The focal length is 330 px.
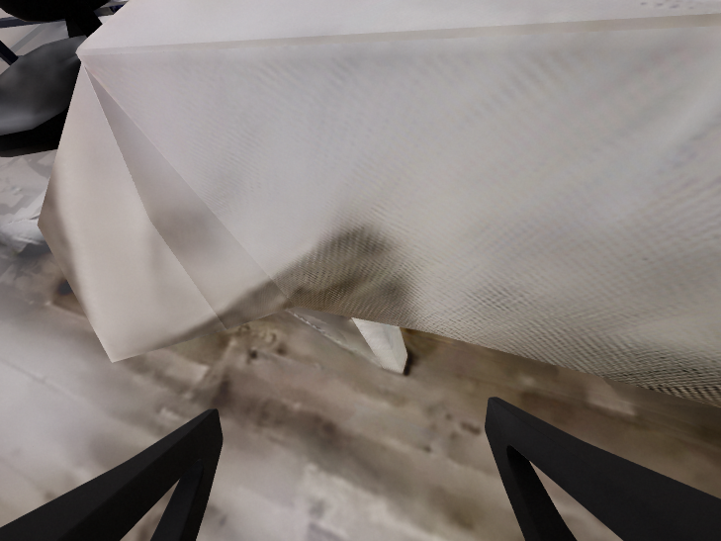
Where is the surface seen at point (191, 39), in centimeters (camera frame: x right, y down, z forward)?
(-6.5, -8.9, 12.5)

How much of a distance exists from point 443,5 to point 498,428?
0.13 metres

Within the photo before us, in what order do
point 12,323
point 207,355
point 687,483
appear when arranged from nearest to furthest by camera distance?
point 687,483
point 207,355
point 12,323

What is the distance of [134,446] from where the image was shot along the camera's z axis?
83.4cm

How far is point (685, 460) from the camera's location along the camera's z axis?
62.0cm

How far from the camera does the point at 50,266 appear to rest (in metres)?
1.23

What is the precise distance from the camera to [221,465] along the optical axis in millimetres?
771

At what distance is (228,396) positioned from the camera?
0.85 metres

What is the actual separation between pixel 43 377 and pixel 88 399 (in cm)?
21.6

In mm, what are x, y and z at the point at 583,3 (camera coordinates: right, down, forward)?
(57, -69, 85)

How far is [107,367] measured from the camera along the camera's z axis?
0.96 m

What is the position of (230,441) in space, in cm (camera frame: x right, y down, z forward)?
(-31.7, 41.9, 79.3)

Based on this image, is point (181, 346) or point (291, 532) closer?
point (291, 532)

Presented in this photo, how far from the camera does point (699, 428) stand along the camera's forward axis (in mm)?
638

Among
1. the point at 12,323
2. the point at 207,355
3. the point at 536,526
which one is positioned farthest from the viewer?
the point at 12,323

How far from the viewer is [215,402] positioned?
848 millimetres

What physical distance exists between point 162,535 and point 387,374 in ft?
2.45

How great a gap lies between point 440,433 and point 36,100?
124.1 cm

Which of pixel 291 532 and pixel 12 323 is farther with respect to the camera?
pixel 12 323

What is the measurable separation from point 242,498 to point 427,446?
431 millimetres

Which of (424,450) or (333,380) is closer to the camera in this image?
(424,450)

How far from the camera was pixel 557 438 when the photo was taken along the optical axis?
0.08 metres
